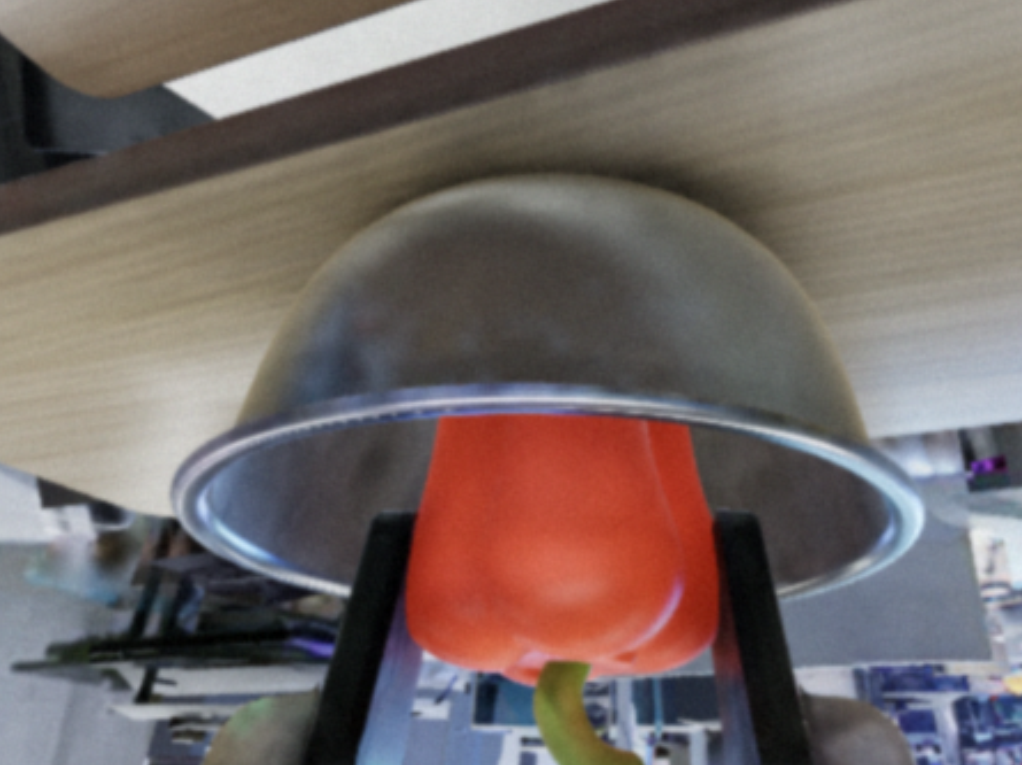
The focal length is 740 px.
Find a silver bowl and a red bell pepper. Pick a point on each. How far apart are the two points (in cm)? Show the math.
Silver bowl: pixel (393, 329), depth ≈ 9.3 cm
Red bell pepper: pixel (573, 591), depth ≈ 9.3 cm
Offset in the image plane ≈ 4.0 cm
Depth offset = 9.3 − 9.3 = 0.0 cm
Distance = √(offset in the image plane² + depth offset²) = √(4.0² + 0.0²) = 4.0 cm
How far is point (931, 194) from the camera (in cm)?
12.4
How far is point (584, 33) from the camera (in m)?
0.108
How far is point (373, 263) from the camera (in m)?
0.104
